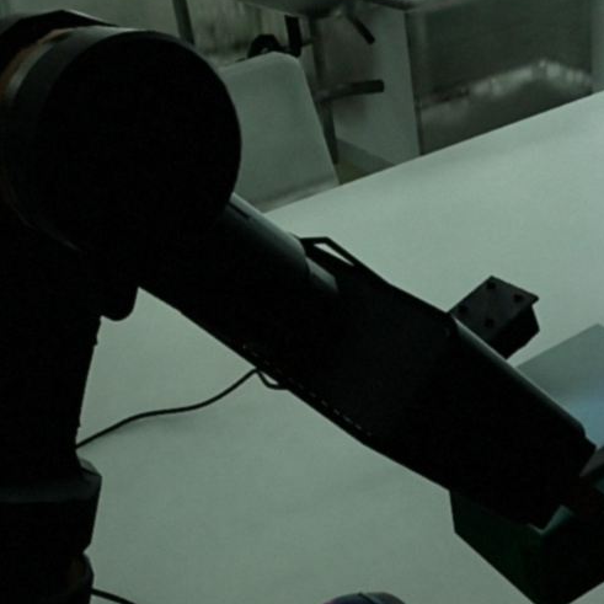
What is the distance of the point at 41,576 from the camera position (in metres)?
0.271

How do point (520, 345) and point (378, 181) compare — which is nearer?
point (520, 345)

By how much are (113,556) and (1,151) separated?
0.685m

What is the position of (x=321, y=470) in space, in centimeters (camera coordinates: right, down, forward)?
(1.7, 14.6, 93.0)

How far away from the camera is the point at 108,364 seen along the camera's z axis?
113.1 centimetres

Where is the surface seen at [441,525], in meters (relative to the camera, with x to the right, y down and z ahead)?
(0.110, 0.177, 0.850)

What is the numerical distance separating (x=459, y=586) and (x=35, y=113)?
645mm

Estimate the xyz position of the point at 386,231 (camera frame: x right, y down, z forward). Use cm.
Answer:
(10.2, -8.4, 130.9)

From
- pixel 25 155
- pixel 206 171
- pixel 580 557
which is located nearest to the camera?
pixel 25 155

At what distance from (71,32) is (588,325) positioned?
2.955 feet

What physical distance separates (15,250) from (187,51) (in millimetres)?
67

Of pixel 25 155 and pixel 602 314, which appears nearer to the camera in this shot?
pixel 25 155

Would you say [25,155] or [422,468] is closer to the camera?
[25,155]

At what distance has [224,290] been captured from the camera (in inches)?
13.32

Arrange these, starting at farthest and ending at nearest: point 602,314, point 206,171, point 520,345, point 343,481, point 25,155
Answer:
1. point 602,314
2. point 343,481
3. point 520,345
4. point 206,171
5. point 25,155

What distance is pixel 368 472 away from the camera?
0.919m

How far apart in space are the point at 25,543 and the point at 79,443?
762mm

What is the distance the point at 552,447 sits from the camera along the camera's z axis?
373 mm

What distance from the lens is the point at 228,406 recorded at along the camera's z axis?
103.4 centimetres

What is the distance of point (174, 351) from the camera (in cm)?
113.7

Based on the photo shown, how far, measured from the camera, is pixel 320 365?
36.4 cm

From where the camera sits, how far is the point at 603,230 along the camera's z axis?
123.6 cm

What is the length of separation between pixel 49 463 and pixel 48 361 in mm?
28
